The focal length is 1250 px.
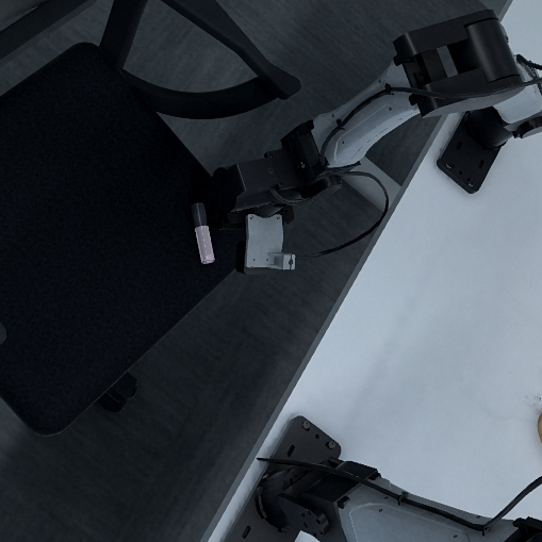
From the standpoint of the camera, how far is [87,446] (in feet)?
7.105

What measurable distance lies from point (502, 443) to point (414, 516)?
41.0cm

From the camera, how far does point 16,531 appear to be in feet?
6.770

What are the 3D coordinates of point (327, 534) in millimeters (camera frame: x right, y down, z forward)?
(58, 270, 1295)

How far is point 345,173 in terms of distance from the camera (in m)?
1.522

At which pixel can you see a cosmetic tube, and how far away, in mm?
[206, 256], 1802 mm

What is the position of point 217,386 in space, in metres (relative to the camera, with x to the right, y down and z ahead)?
(-0.098, 0.212, 2.318)

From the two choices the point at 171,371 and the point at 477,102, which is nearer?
the point at 477,102

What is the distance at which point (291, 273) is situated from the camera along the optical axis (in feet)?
8.104

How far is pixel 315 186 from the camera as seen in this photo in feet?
4.991

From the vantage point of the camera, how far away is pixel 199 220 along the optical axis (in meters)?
1.814

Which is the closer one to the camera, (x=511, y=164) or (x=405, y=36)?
(x=405, y=36)

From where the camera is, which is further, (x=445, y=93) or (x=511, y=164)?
(x=511, y=164)

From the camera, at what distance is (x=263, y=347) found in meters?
2.389

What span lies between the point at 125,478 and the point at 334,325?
2.594 feet

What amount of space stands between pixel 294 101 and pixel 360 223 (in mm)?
288

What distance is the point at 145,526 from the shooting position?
2170mm

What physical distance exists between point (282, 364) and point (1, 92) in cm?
73.2
